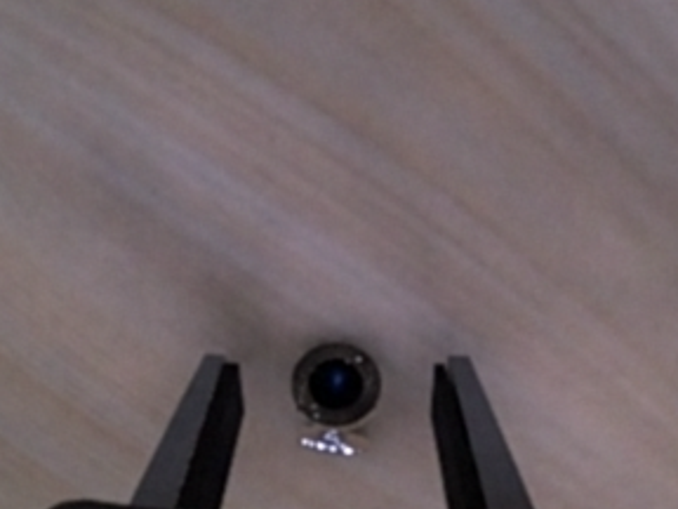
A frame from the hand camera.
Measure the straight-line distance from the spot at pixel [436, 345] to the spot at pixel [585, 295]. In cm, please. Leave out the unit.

3.3

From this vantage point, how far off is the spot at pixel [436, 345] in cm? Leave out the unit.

12.1

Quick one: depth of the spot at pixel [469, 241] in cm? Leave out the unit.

11.2

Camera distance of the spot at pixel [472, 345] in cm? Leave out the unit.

12.1

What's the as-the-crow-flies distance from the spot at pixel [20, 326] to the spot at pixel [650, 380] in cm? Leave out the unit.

14.8

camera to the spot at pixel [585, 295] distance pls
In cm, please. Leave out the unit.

11.6

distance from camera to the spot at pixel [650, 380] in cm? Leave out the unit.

12.4

